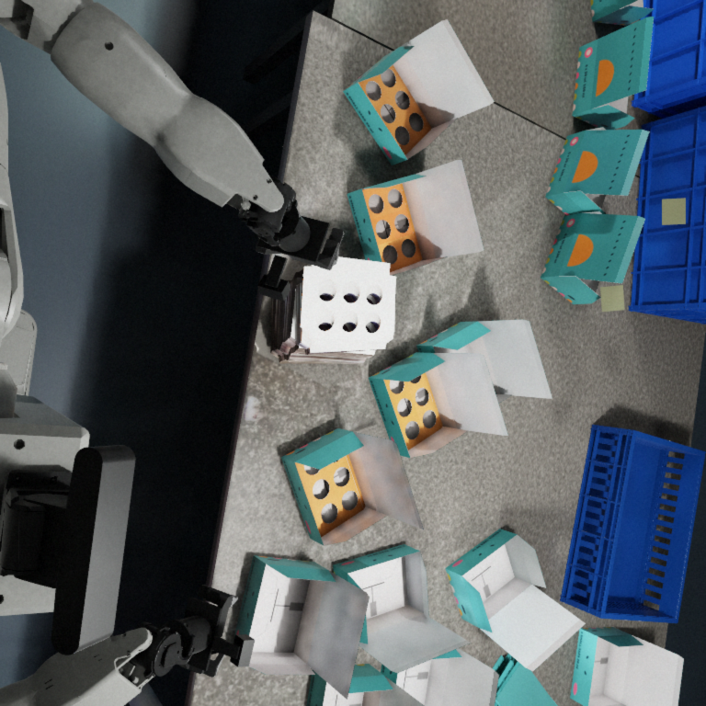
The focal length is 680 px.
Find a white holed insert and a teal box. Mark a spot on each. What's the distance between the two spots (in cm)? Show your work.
White holed insert: pixel (356, 271), depth ≈ 135.7 cm
Teal box: pixel (422, 637), depth ≈ 145.2 cm
Difference in the image plane ≈ 78.5 cm
Depth difference = 145.2 - 135.7 = 9.5 cm
Straight-line distance = sqrt(difference in the image plane^2 + depth difference^2) = sqrt(78.5^2 + 9.5^2) = 79.1 cm
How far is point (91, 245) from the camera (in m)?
1.814
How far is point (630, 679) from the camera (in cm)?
193.0
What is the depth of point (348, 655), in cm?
129.1
